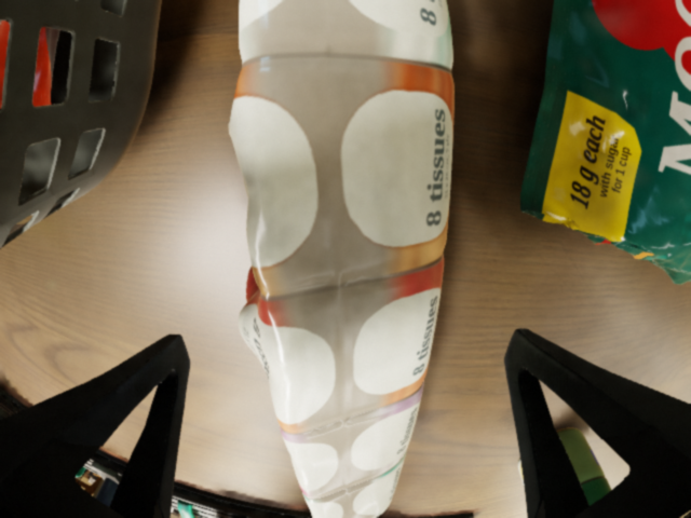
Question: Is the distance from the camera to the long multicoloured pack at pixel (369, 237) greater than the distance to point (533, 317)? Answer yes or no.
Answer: No

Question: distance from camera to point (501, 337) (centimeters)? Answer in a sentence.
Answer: Point (501, 337) appears at a camera distance of 15.8 centimeters.

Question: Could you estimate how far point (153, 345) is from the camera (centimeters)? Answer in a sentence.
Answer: The depth of point (153, 345) is 8.1 centimeters.

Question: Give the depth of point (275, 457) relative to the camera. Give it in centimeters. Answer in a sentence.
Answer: In camera coordinates, point (275, 457) has a depth of 21.7 centimeters.

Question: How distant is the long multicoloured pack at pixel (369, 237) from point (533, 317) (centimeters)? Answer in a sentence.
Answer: The distance from point (533, 317) to the long multicoloured pack at pixel (369, 237) is 13.1 centimeters.

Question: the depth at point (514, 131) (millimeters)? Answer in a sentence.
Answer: Seen from the camera, point (514, 131) lies at a depth of 116 millimeters.

